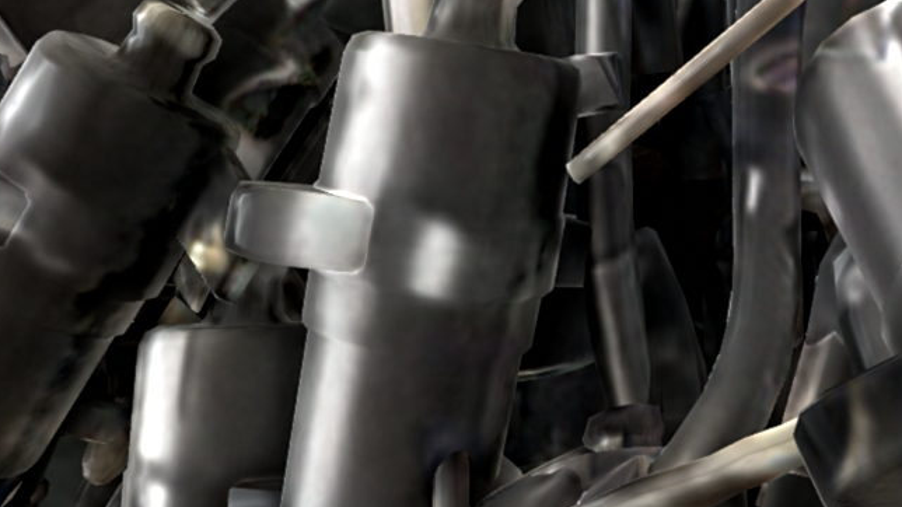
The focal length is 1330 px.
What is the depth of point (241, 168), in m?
0.149
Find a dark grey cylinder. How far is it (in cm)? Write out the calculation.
Position in the image: (385, 364)
Opposite edges: (239, 182), (537, 315)
Apparent span = √((537 − 239)² + (315 − 182)²) = 326 px
Physical span ≈ 3.2 cm
Distance = focal length × physical span / apparent span = 1330 × 3.2 / 326 = 13.1 cm
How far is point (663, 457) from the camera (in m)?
0.121
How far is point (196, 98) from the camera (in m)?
0.157
